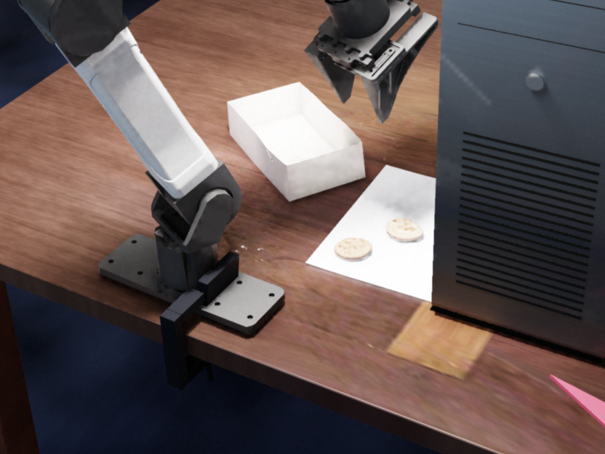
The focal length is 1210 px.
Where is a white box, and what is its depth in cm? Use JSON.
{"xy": [258, 125], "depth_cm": 155.1}
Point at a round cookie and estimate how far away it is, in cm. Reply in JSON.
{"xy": [345, 251], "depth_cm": 130.6}
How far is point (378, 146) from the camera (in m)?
1.50
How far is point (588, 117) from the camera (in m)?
1.03
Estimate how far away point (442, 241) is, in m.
1.18
